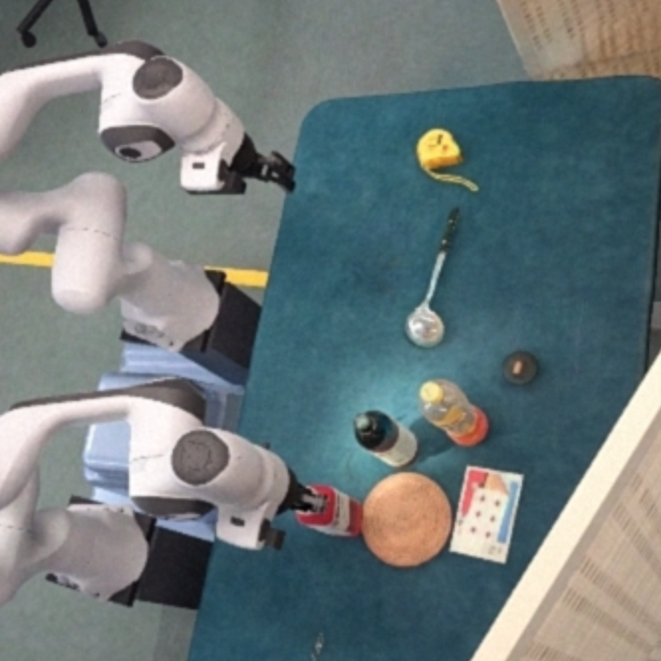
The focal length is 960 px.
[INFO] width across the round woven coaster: 0.16 m
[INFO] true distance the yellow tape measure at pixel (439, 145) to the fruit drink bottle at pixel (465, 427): 0.56 m
